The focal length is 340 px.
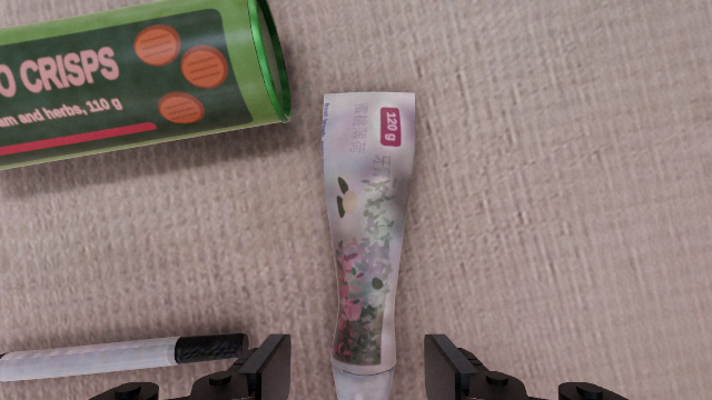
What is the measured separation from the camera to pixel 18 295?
20.6 centimetres

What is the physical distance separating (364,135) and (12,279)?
0.229 metres

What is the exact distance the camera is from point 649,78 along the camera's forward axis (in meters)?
0.212

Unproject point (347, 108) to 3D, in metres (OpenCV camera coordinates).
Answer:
(-0.005, -0.053, 0.199)

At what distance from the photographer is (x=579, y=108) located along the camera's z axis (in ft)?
0.693

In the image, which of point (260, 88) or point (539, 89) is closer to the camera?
point (260, 88)

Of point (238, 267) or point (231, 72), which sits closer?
point (231, 72)

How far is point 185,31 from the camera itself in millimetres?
144

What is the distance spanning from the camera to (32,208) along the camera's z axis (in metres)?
0.208

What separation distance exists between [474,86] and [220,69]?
0.483ft

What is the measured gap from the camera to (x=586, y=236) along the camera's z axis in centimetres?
20.9

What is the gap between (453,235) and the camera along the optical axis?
208 mm

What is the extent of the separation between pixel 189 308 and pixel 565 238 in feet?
0.763

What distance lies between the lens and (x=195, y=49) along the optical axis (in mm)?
145

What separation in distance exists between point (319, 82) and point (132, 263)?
15.9cm

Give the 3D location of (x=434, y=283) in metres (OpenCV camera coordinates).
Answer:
(0.048, 0.051, 0.207)

